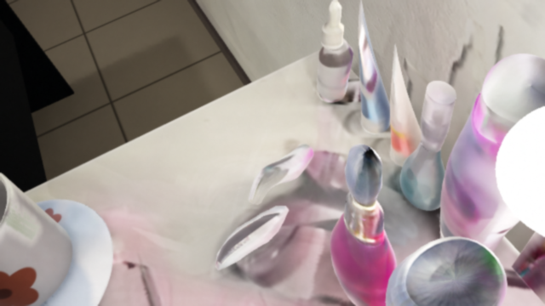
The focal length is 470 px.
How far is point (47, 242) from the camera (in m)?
0.375
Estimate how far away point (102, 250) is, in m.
0.414
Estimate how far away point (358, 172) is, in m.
0.216
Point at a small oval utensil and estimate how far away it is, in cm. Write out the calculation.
Pixel: (240, 246)
Edges: (216, 258), (287, 212)
Span in the image = sqrt((287 - 216)^2 + (258 - 212)^2) = 85 px
Actual span: about 6.4 cm
Depth = focal length * actual span / span in the image = 470 * 6.4 / 85 = 35.4 cm
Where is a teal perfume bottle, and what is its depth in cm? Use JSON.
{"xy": [425, 172], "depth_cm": 35.2}
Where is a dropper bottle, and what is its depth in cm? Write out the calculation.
Pixel: (332, 38)
Edges: (320, 49), (353, 53)
Span in the image = sqrt((353 - 320)^2 + (53 - 49)^2) = 33 px
Actual span: about 3.0 cm
Depth = focal length * actual span / span in the image = 470 * 3.0 / 33 = 42.7 cm
